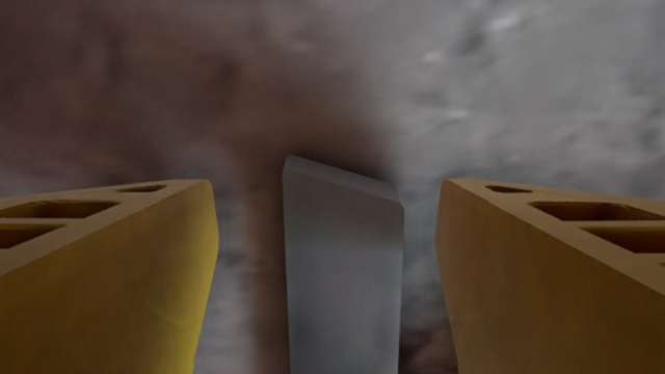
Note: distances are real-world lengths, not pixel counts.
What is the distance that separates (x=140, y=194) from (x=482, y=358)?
49mm

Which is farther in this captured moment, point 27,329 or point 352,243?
point 352,243

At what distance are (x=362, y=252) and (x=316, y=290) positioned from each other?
1.1 centimetres

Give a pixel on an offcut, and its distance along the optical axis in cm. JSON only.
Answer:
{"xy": [337, 315], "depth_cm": 9.1}

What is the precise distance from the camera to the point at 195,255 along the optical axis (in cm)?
7.3

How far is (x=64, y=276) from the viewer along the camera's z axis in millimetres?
40

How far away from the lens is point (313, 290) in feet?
0.29

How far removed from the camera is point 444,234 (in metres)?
0.08

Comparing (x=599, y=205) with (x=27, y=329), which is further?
(x=599, y=205)

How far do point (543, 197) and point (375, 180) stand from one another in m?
0.03

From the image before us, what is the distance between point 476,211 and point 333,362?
0.05 m

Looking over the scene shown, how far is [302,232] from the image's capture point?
8.4cm

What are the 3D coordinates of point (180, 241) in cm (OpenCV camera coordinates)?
(-2.1, 0.7, 6.7)

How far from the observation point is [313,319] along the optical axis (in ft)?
0.30

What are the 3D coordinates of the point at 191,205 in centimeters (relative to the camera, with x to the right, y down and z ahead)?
(-2.1, 0.3, 7.1)

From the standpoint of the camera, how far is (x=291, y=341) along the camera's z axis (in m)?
0.09

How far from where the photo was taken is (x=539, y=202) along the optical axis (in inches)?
2.30

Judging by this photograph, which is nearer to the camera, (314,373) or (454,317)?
(454,317)
